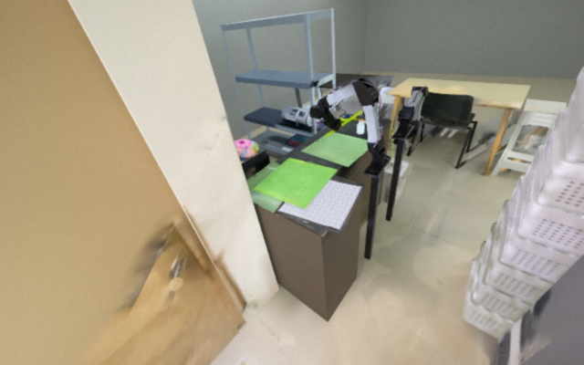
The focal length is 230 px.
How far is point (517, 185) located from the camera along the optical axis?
121.1 centimetres

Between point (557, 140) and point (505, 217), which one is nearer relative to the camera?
point (557, 140)

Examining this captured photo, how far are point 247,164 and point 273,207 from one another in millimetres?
413

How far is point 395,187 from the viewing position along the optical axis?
1.830 metres

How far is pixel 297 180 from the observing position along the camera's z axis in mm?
1291

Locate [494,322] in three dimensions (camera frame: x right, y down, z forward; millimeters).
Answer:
(1070, 742, 1240)

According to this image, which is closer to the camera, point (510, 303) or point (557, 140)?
point (557, 140)

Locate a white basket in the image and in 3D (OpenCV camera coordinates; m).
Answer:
(571, 241), at (0.995, 0.209, 0.833)

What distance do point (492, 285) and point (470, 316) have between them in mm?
322

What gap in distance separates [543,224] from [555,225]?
29mm

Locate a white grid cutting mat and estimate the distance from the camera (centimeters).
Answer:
(334,211), 106.6 centimeters

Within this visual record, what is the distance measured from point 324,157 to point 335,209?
0.468 metres

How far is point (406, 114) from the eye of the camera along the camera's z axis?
1.500m

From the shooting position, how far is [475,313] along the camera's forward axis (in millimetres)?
1289

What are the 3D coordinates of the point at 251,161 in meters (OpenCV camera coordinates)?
(-0.252, -0.127, 1.454)

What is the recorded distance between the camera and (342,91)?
46.34 inches

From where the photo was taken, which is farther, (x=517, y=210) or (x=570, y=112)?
(x=517, y=210)

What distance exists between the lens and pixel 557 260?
887 millimetres

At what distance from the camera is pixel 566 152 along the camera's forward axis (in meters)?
0.761

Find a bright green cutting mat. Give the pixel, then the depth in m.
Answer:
[307,183], 1.255 m
